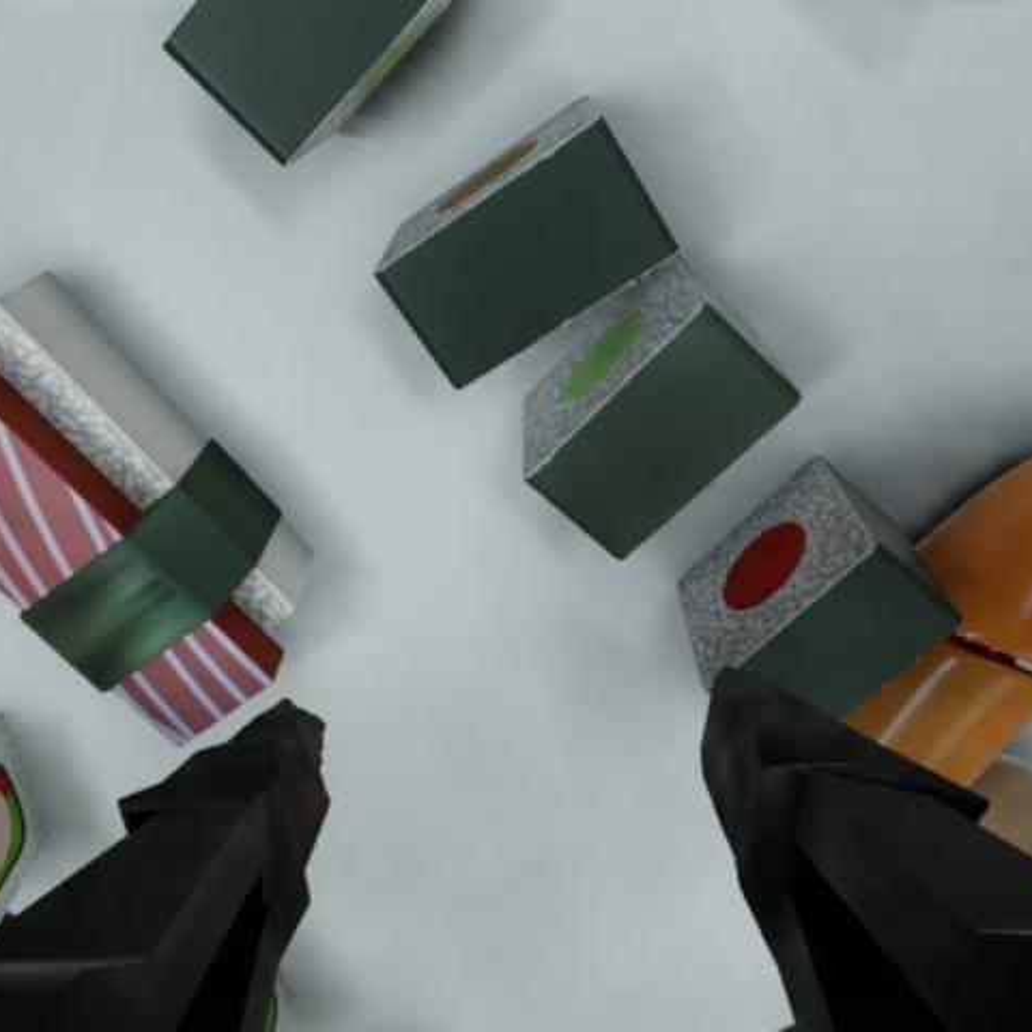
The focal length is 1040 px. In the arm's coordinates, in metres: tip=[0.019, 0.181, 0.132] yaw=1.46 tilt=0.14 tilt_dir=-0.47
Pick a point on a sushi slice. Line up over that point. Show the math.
Sushi slice: pixel (581, 426)
Spot straight below the gripper: (519, 500)
Offset right in the image ≈ 0.009 m
Offset up in the image ≈ 0.029 m
Image right, in the arm's axes = (cos(yaw), sin(yaw)) = (cos(1.46), sin(1.46)) = (0.111, 0.994)
Image up, in the arm's axes = (-sin(yaw), cos(yaw)) = (-0.994, 0.111)
Move = offset right · image right + offset up · image up = 0.009 · (0.111, 0.994) + 0.029 · (-0.994, 0.111) = (-0.028, 0.012) m
Goal = tip + move = (0.019, 0.181) + (-0.028, 0.012) = (-0.009, 0.193) m
Length of the move = √((-0.028)² + 0.012²) = 0.030 m
Lined up already (within 0.02 m)? 0.030 ≥ 0.02, so no
